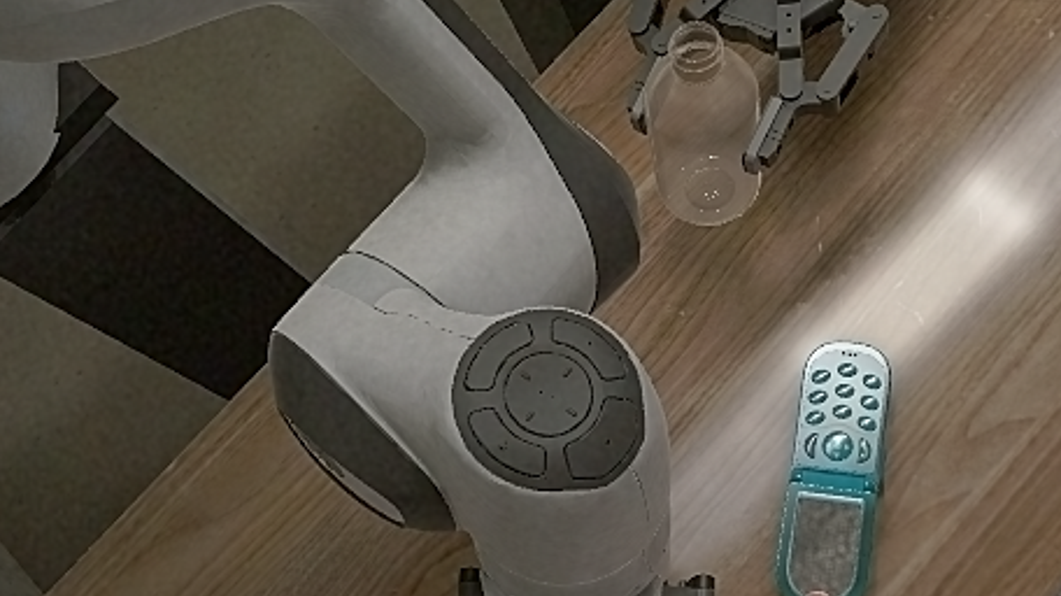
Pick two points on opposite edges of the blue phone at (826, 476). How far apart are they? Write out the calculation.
Real size ≈ 4.8 cm
Endpoints: (791, 471), (876, 484)
Size in pixels = √((876 − 791)² + (484 − 471)²) = 86 px
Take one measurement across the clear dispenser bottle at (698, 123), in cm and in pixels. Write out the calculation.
Real size ≈ 5.7 cm
Endpoints: (646, 123), (757, 123)
Size in pixels = 757 − 646 = 111 px
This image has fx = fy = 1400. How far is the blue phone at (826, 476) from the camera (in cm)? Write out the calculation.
Distance from the camera = focal length × real size / size in pixels = 1400 × 4.8 / 86 = 78.1 cm
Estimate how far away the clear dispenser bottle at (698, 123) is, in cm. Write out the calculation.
Distance from the camera = focal length × real size / size in pixels = 1400 × 5.7 / 111 = 71.9 cm
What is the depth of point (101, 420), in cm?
192.8
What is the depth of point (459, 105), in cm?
55.9
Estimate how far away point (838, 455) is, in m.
0.81
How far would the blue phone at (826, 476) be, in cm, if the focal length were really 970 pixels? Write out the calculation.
Distance from the camera = focal length × real size / size in pixels = 970 × 4.8 / 86 = 54.1 cm
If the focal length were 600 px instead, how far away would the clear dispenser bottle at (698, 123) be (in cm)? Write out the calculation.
Distance from the camera = focal length × real size / size in pixels = 600 × 5.7 / 111 = 30.8 cm
